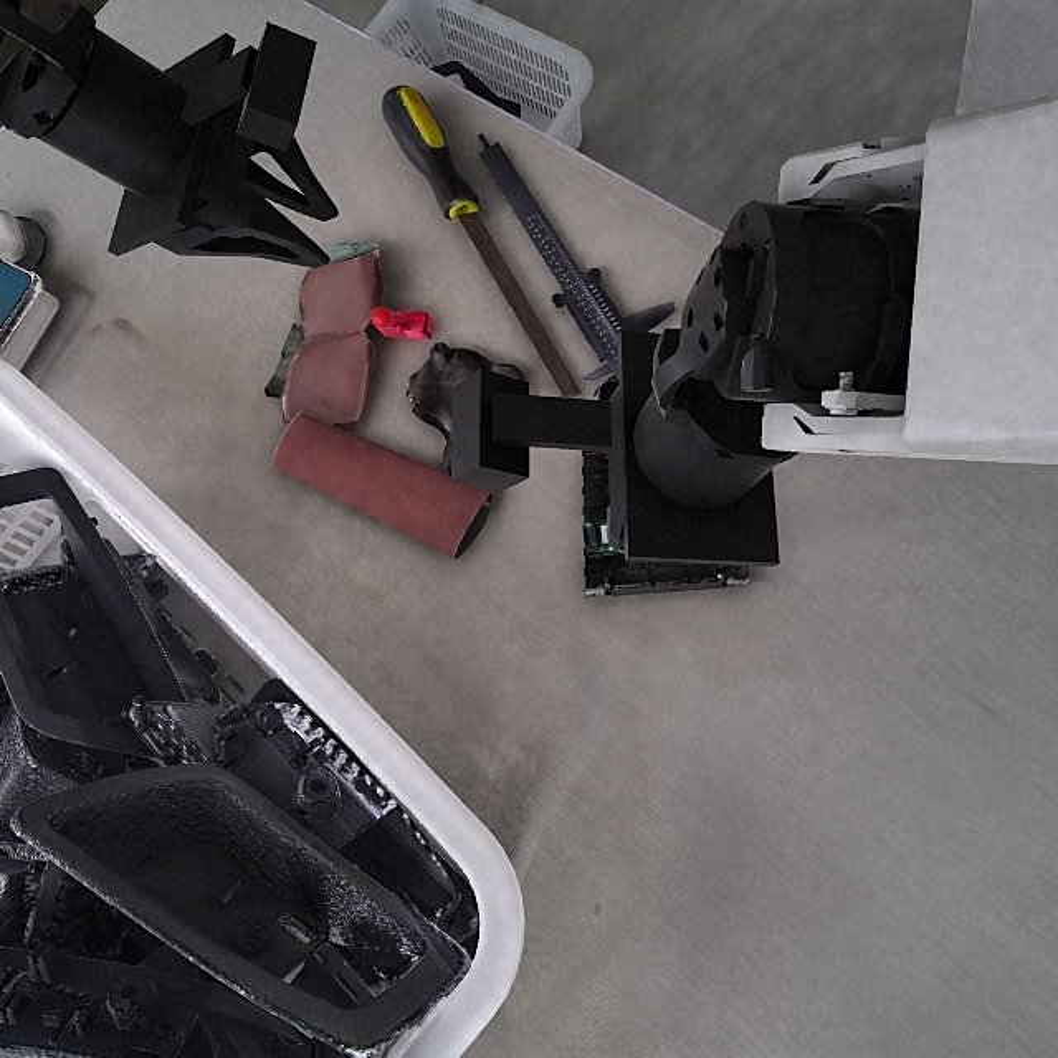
I'm trying to figure out if the plastic basket located at (417,14) or the dusty pink rolled sheet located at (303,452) is closer to the camera. Which?
Answer:
the dusty pink rolled sheet
From this vantage point, how far off is the metal file? Answer in m.
Answer:
0.717 m
How far is the metal file located at (427,154) from the plastic basket located at (417,14)? Answer in m.
Answer:
1.016 m
will need to grip the dusty pink rolled sheet, how wide is it
Answer in m.
Answer:
0.043 m
Can you tell how far the black vernier caliper is from the camera? Answer in m.
Answer:
0.676 m
